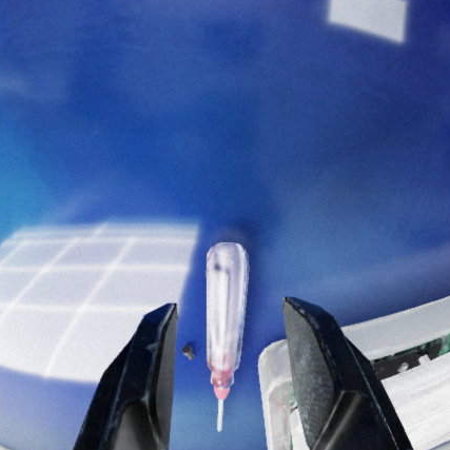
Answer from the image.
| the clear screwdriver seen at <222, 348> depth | 5 in |
